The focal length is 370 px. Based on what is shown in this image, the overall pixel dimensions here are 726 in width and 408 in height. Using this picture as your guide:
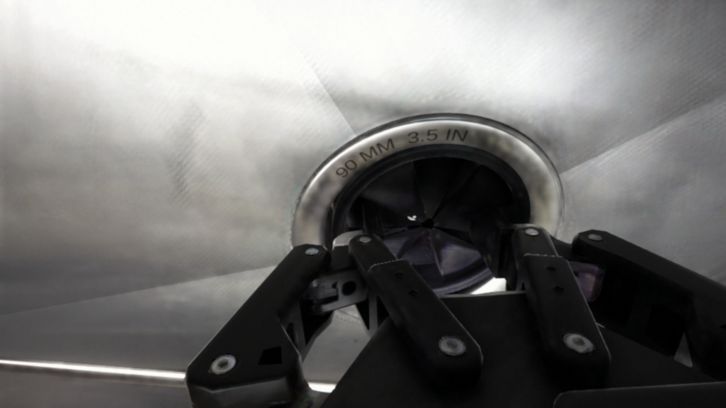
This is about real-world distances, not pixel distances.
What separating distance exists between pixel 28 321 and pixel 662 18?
0.277m

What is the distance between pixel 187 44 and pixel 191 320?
0.424ft

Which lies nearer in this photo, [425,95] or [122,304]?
[425,95]

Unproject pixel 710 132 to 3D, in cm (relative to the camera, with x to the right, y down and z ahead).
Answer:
(12.6, -2.6, 13.3)

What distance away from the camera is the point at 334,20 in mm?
106

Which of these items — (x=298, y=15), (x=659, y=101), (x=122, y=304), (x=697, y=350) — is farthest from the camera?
(x=122, y=304)

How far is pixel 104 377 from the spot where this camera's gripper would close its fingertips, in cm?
18.4

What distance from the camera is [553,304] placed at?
0.084 meters

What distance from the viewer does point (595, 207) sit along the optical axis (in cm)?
15.2

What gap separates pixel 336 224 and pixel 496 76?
81mm

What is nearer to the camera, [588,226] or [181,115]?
[181,115]

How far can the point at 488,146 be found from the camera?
13.4 centimetres

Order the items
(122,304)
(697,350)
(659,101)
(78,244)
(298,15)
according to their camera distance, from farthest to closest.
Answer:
(122,304) → (78,244) → (659,101) → (298,15) → (697,350)

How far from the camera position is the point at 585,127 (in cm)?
13.1

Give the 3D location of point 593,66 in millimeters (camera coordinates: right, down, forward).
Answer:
(74, -44, 117)

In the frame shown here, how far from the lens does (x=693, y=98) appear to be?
0.125 metres

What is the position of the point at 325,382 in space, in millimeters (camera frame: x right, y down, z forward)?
(-21, 102, 208)

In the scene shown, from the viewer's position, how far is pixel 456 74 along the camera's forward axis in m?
0.117

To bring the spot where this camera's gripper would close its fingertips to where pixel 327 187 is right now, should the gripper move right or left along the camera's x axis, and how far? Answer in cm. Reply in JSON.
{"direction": "left", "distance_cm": 4.2}

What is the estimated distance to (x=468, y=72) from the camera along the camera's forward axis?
117 mm

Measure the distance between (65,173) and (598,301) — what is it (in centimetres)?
19.0

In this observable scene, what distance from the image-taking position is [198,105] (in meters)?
0.118

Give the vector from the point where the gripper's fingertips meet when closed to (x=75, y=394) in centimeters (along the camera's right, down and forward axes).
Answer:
(-17.1, 9.0, 0.7)

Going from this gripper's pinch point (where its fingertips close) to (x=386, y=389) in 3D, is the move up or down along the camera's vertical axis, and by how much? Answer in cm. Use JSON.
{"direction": "down", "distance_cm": 3.3}

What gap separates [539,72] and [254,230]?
0.392ft

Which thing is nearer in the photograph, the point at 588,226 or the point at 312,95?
the point at 312,95
